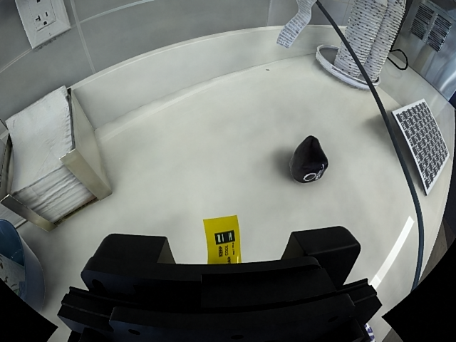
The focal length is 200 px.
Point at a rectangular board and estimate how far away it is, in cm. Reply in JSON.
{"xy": [413, 119], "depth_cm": 34.5}
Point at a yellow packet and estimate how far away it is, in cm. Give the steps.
Position in the image: (216, 229)
Endpoints: (206, 242), (240, 238)
Size in the image = sqrt((240 - 206)**2 + (242 - 238)**2) = 34 px
True size ~ 2.8 cm
Distance = focal length * true size / size in the image = 200 * 2.8 / 34 = 16.5 cm
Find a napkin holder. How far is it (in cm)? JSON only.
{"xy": [85, 155], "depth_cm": 21.3}
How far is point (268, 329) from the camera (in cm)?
2.9
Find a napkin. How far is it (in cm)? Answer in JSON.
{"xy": [35, 150], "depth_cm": 20.6}
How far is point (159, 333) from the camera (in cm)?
2.8
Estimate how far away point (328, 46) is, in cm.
55.8
